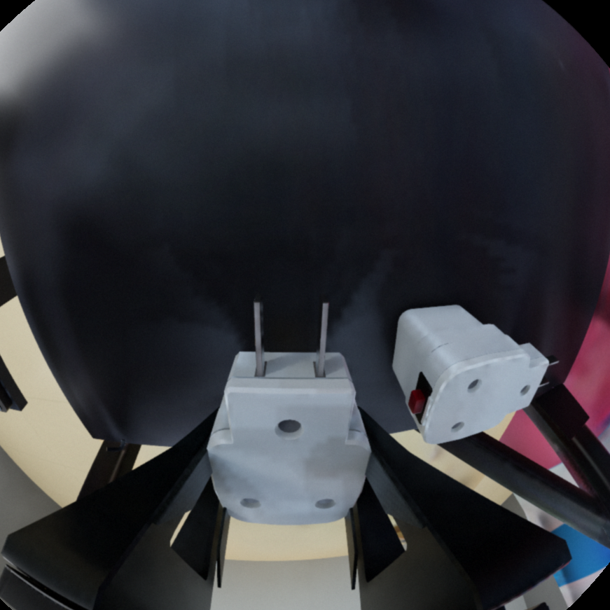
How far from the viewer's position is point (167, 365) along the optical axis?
12.7 centimetres

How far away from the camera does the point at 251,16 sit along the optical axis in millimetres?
65

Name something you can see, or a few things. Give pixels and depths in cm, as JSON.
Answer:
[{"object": "white electrical fitting", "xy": [461, 395], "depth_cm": 8.4}]

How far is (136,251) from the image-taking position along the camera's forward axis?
0.102 m

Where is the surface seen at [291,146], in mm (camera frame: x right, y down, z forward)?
(-4, -58, 91)

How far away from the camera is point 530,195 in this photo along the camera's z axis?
10.2cm

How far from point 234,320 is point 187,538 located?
0.290 ft

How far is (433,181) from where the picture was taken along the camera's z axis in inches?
3.90

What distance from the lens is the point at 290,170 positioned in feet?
0.311

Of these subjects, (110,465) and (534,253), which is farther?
(110,465)

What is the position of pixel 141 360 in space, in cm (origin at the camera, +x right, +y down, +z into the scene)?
(-8.4, 2.8, 12.5)

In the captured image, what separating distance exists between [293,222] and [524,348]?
11.1 cm

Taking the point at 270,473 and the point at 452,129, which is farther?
the point at 452,129

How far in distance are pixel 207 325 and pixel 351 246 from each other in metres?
0.071

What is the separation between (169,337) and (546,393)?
27.7 cm

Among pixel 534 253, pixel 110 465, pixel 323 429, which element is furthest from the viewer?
pixel 110 465

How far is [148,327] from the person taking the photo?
0.117 meters

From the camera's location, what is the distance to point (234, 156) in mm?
91
